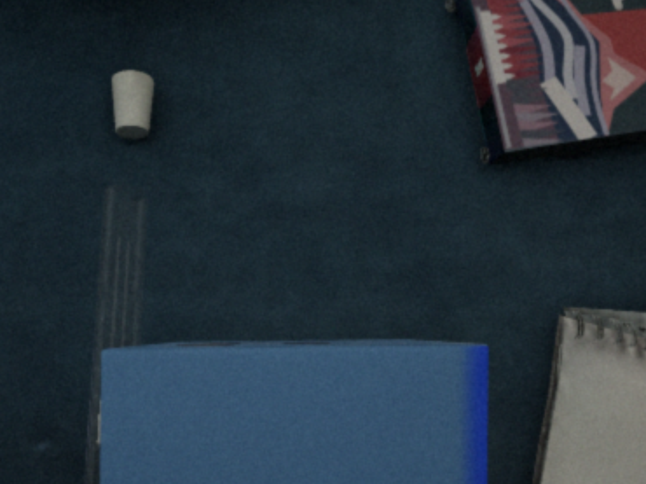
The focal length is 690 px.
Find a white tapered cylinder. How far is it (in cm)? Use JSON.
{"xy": [133, 119], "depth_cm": 32.0}
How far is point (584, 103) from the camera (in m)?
0.322
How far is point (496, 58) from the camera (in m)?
0.331
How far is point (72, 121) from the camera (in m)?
0.337
